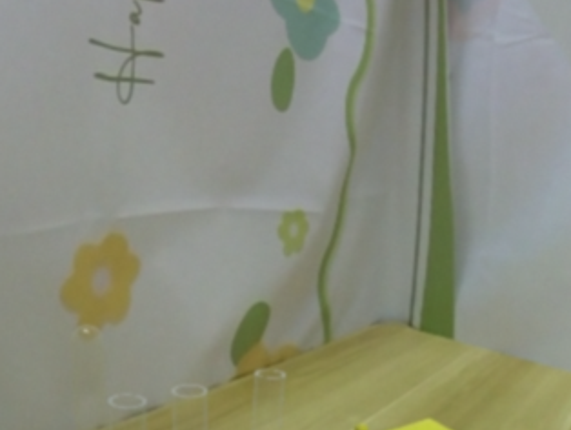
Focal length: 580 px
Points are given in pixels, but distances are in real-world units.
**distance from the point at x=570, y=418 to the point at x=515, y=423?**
Around 69 millimeters

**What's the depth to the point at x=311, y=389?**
Around 570 millimeters

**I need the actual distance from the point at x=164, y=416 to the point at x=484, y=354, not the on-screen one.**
Around 423 millimeters

